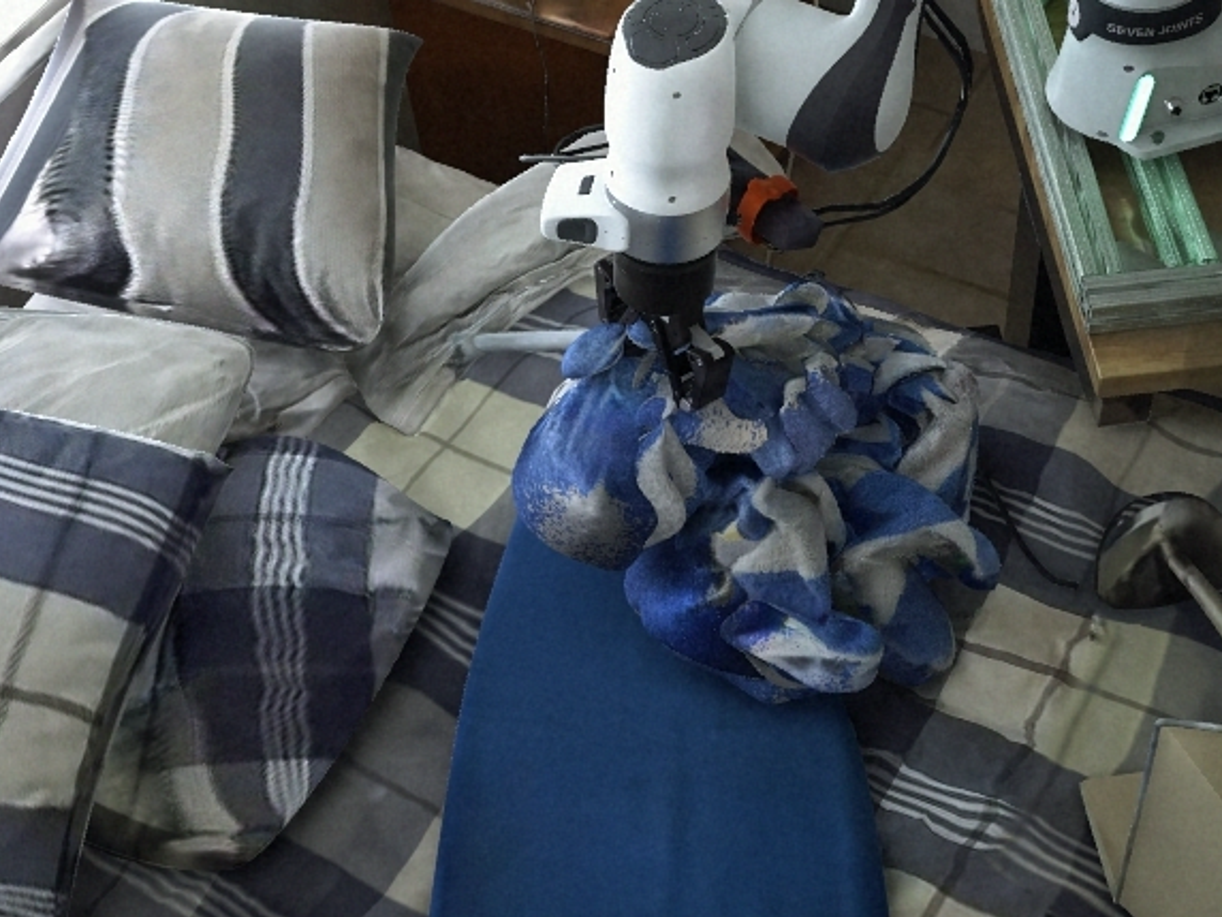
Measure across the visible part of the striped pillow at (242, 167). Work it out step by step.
Physical size ≈ 39.9 cm
Edge pixels: (20, 124), (395, 198)
Size in the image = sqrt((395 - 20)^2 + (198 - 124)^2) = 382 px
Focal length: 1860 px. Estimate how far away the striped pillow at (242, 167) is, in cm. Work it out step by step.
Depth = focal length * physical size / size in the image = 1860 * 39.9 / 382 = 194.3 cm
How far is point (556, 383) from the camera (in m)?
1.830
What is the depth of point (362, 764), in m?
1.563
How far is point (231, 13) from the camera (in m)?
2.030
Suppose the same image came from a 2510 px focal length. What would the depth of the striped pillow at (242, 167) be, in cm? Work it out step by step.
Depth = focal length * physical size / size in the image = 2510 * 39.9 / 382 = 262.2 cm
